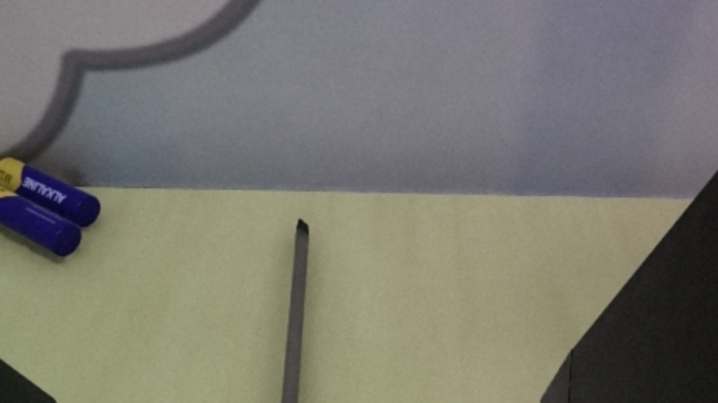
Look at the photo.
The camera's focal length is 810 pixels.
Estimate how far from the lens the spot at [37, 292] is. (Unit: centimeters) Answer: 30.2 cm
Estimate how far from the lens the spot at [396, 388] is. (Unit: centimeters) Answer: 26.8 cm
Estimate how far from the lens the spot at [22, 346] is. (Unit: centimeters) Answer: 28.2 cm
Estimate how far from the lens the spot at [416, 207] is. (Unit: centimeters) Answer: 34.3 cm
Estimate how far from the lens the spot at [618, 218] is. (Unit: centimeters) Answer: 33.8 cm
Estimate how far from the lens the spot at [135, 246] is. (Unit: centimeters) Answer: 32.3 cm
